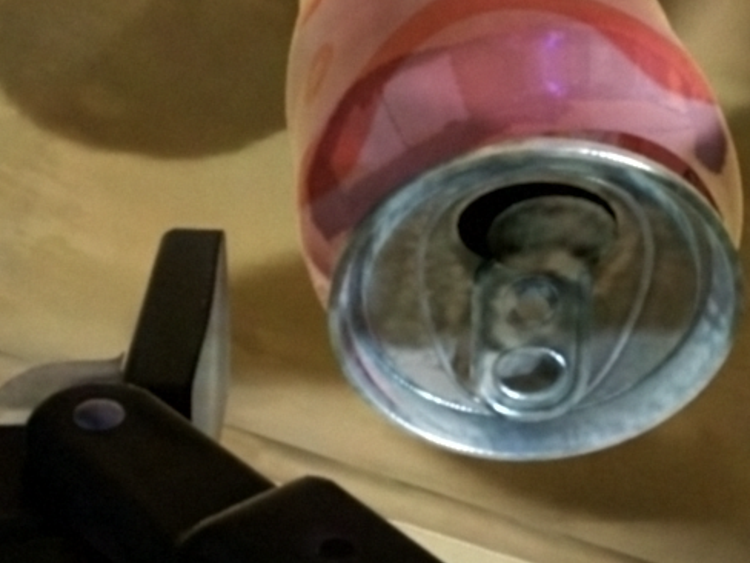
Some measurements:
### Give me the in-plane correction for aiming the gripper at the pink soda can. (Unit: centimetres) Answer in JSON. Positive means left and up.
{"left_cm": 0.3, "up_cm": 0.3}

### How far does the point at x=292, y=451 sit from the gripper fingertips? (Unit: centimetres) Answer in JSON.
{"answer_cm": 20.9}

### What is the distance between the camera and the pink soda can? (Unit: centimetres) Answer in JSON.
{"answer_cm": 17.7}

